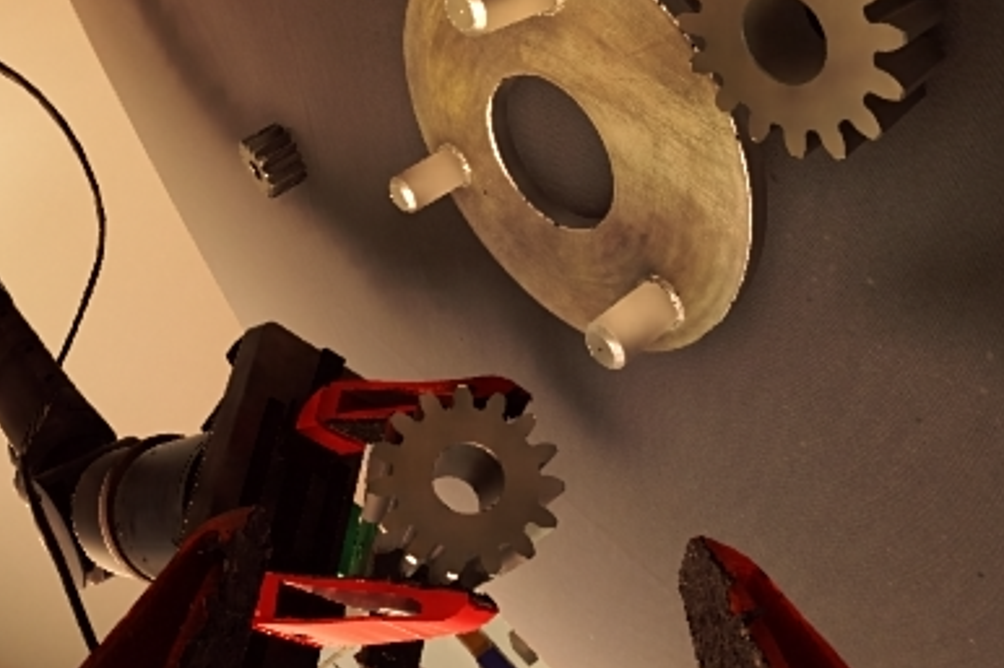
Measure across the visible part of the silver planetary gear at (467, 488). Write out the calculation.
Physical size ≈ 4.0 cm
Edge pixels: (367, 468), (545, 504)
Apparent size = √((545 - 367)² + (504 - 468)²) = 182 px
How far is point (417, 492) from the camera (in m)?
0.133
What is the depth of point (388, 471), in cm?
14.0
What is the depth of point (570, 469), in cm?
32.6
